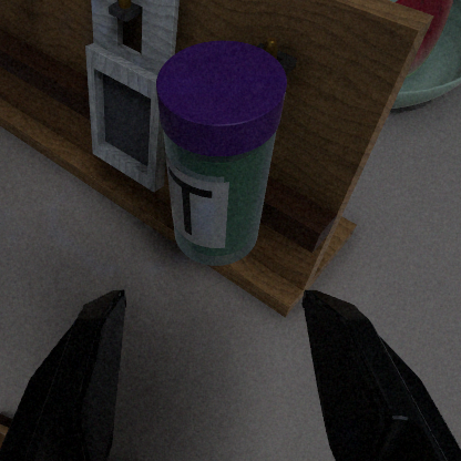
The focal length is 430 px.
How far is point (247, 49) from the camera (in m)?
0.13
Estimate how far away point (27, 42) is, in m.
0.25
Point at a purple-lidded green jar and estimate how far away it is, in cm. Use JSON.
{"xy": [236, 108], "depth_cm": 12.2}
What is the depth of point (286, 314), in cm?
24.1
